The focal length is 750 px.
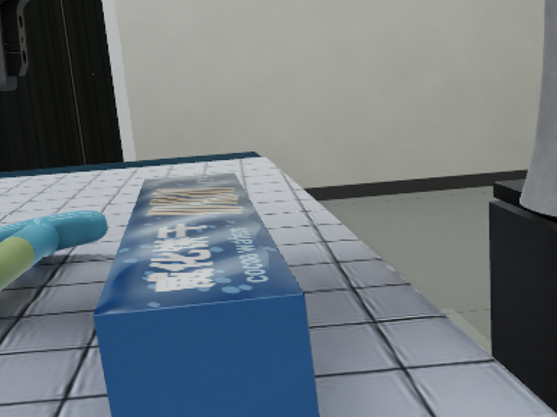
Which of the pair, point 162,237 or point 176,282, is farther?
point 162,237

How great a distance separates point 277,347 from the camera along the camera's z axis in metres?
0.175

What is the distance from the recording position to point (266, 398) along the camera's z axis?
0.581 feet

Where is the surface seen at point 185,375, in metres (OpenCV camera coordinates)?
(-0.021, 0.038, 0.174)

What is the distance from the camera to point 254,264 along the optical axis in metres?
0.197

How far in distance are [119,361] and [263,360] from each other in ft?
0.108

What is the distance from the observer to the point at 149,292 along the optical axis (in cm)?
18.1

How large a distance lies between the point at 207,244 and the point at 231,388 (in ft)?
0.184

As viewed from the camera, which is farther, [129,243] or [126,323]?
[129,243]

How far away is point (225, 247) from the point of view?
0.217 metres

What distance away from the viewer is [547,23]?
477mm

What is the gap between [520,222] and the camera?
506 millimetres

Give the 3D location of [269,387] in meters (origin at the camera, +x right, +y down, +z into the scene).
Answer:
(-0.002, 0.042, 0.177)

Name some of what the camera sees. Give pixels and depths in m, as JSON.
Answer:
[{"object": "blue box", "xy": [192, 396], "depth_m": 0.175}]

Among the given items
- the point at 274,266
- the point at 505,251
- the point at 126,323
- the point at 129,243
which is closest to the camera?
the point at 126,323

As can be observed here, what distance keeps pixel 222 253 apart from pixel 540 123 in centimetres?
34.0

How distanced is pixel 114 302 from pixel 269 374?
4.0 cm

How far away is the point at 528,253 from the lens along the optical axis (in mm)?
497
